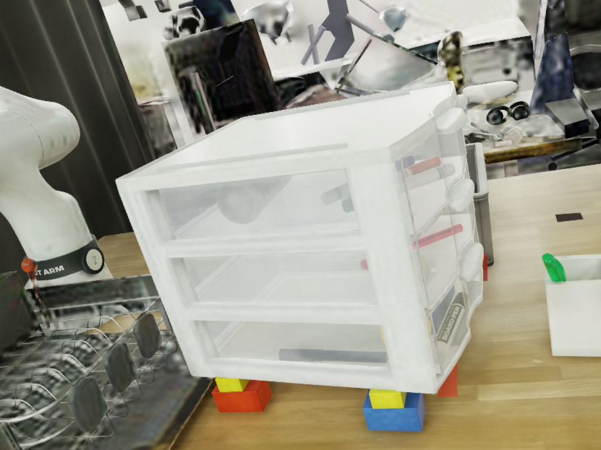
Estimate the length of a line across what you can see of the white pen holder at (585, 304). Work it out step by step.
Actual span ~ 11.5 cm
Edges: (578, 254), (582, 356)
Span in the image = sqrt((582 - 578)**2 + (356 - 254)**2) = 102 px
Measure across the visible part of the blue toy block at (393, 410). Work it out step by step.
Actual span ~ 6.8 cm
Edges: (362, 409), (425, 411)
Span in the image = sqrt((425 - 362)**2 + (411 - 409)**2) = 63 px
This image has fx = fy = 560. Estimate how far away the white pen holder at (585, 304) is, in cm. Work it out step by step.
Distance from the camera = focal length * actual span / span in the image = 560 * 11.5 / 102 = 63.1 cm
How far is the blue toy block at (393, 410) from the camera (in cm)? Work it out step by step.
Distance from the camera = focal length * actual span / span in the image = 560 * 6.8 / 63 = 60.4 cm
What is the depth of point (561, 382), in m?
0.61
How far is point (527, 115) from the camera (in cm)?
159.8
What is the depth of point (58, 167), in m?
1.47
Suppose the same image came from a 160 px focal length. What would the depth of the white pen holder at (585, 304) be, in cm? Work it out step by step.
Distance from the camera = focal length * actual span / span in the image = 160 * 11.5 / 102 = 18.0 cm
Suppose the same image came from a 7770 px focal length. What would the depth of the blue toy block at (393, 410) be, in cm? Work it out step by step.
Distance from the camera = focal length * actual span / span in the image = 7770 * 6.8 / 63 = 838.7 cm
